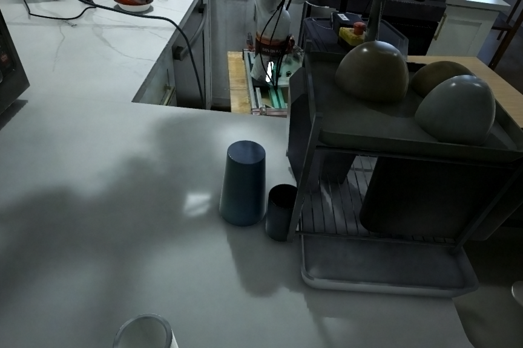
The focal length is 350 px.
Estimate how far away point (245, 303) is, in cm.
50.0
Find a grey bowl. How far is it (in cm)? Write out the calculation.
Position in the image: (473, 121)
Edge pixels: (428, 93), (492, 125)
Size in the image = √((492 - 428)² + (125 - 93)²) = 72 px
True size ≈ 8.7 cm
Depth = focal length × true size / size in the image = 350 × 8.7 / 72 = 42.3 cm
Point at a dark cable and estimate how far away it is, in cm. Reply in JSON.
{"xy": [128, 12], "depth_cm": 113.0}
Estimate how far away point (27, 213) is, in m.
0.568
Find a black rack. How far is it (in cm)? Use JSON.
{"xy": [322, 170], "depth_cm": 66.0}
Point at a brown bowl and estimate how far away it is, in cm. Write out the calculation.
Position in the image: (383, 61)
Edge pixels: (342, 60), (408, 82)
Size in the image = √((408 - 342)² + (82 - 60)²) = 70 px
True size ≈ 10.1 cm
Depth = focal length × true size / size in the image = 350 × 10.1 / 70 = 50.5 cm
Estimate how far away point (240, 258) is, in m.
0.553
